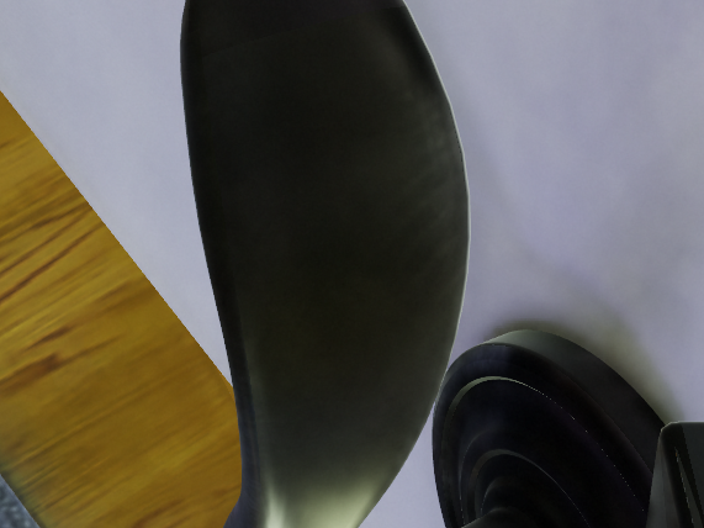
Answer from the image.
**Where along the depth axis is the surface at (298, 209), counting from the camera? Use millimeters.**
100 millimeters

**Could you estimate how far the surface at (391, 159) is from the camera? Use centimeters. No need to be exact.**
10 centimeters

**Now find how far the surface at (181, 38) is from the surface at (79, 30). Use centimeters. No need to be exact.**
24 centimeters

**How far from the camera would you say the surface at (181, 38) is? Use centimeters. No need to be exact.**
10 centimeters

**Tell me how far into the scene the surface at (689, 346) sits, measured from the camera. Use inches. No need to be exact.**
6 inches

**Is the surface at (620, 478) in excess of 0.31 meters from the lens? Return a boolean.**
false

